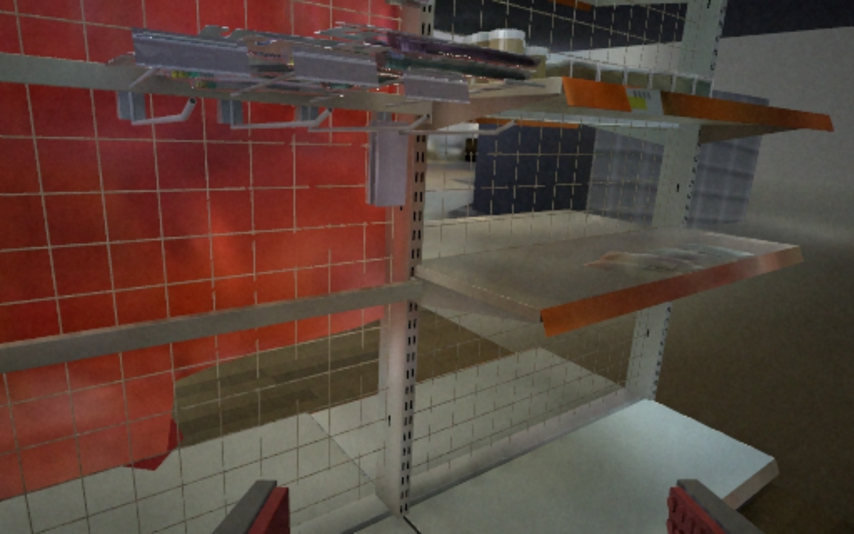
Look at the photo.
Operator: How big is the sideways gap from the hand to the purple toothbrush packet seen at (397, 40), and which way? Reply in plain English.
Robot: Looks like 36 millimeters left.
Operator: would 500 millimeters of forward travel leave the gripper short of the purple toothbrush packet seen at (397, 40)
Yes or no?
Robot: No.
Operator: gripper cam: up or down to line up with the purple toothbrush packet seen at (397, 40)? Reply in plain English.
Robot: It's up.
